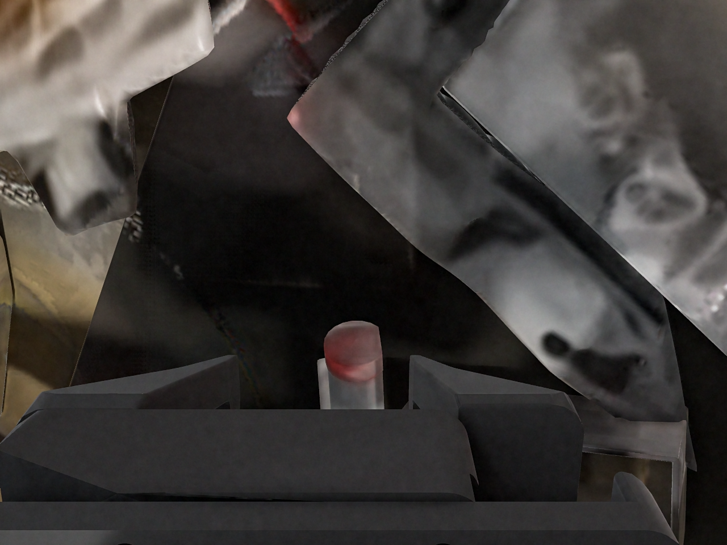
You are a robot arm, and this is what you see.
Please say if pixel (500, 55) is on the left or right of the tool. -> Right
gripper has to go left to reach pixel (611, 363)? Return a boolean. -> False
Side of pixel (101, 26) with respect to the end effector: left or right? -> Left
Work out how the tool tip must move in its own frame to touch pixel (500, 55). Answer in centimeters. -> 4.4 centimeters right, 7.8 centimeters up and 2.3 centimeters forward
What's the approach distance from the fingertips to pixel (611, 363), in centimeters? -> About 1.2 centimeters
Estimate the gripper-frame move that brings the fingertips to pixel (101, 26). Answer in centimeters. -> 5.8 centimeters left, 8.4 centimeters up and 3.5 centimeters forward
